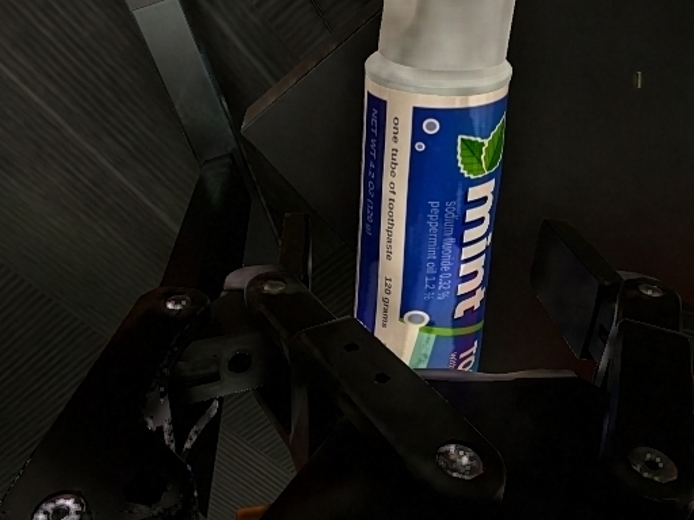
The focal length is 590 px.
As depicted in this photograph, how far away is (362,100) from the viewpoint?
161 millimetres

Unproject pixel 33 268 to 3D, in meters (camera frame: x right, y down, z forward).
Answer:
(-0.538, 0.015, 1.013)

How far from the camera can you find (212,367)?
0.118m

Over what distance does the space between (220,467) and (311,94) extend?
1262mm

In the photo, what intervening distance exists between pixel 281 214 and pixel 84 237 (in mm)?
331

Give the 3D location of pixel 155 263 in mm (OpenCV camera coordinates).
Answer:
(-332, 6, 1022)

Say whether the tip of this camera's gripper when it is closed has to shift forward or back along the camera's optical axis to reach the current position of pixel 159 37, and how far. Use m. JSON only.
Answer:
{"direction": "forward", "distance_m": 0.592}

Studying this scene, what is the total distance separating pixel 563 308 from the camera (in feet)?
0.495

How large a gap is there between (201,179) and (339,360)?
72.3 centimetres

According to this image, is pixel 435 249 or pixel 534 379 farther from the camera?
pixel 435 249

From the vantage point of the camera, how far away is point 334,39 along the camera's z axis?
0.164m

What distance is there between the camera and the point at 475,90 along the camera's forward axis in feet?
0.412

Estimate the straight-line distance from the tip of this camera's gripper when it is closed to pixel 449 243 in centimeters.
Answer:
2.7

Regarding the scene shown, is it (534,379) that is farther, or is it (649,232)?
(649,232)

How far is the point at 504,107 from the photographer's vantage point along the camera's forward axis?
0.137m

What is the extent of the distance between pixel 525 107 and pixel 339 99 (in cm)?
5.2

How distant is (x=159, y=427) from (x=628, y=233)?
0.154 meters

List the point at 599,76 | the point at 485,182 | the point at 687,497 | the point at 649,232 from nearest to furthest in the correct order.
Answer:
the point at 687,497 < the point at 485,182 < the point at 599,76 < the point at 649,232

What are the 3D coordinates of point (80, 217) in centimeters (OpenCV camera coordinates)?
(-43.7, -7.0, 97.1)

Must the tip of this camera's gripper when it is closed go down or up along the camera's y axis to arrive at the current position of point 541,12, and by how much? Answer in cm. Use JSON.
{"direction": "up", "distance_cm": 5.7}

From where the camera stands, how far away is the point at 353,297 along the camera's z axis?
1.083 metres

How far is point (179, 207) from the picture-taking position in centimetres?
97.3

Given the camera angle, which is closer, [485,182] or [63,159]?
[485,182]

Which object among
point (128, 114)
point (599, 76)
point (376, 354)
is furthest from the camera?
point (128, 114)

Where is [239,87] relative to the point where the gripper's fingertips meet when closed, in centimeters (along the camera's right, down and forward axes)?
(-18.2, -25.1, 70.7)

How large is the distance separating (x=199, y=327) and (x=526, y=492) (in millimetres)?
64

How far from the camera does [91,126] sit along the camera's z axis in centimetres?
89.7
